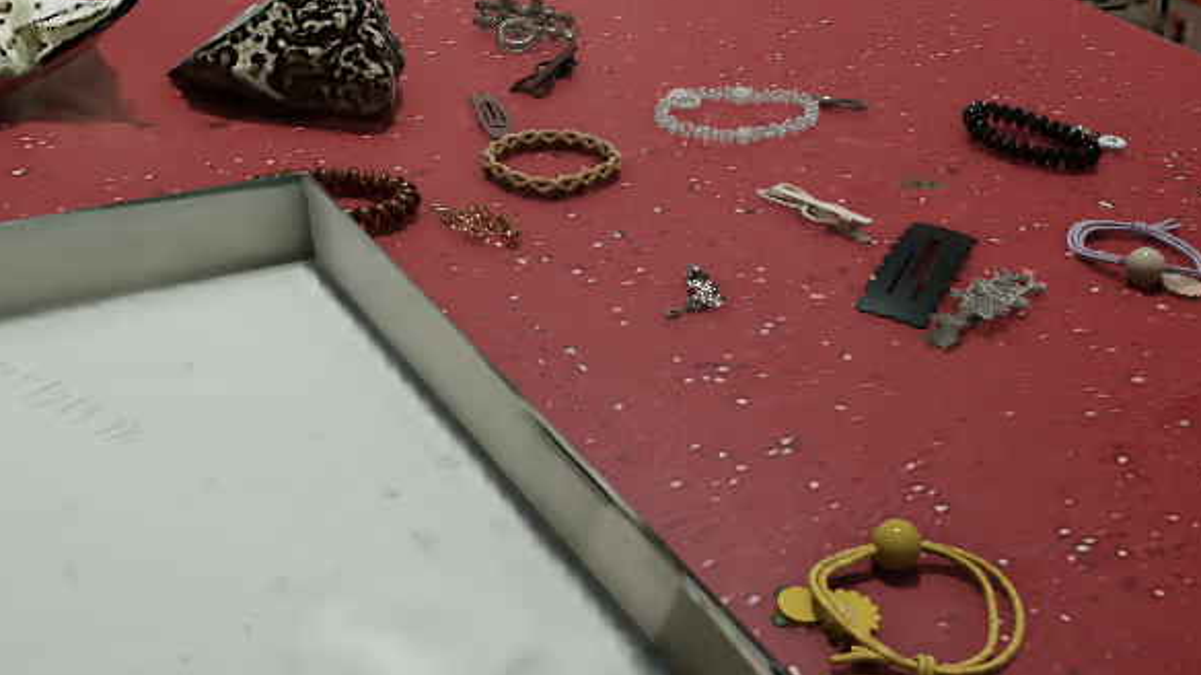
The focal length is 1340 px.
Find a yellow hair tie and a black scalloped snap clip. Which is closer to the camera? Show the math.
Yellow hair tie: at (899, 536), depth ≈ 35.4 cm
Black scalloped snap clip: at (951, 252), depth ≈ 51.8 cm
Compare the depths: 35.4 < 51.8
Closer to the camera: yellow hair tie
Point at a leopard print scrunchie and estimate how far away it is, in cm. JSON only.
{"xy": [330, 66], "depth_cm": 57.3}
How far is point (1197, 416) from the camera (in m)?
0.441
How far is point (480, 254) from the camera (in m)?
0.495
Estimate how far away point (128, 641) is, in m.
0.312
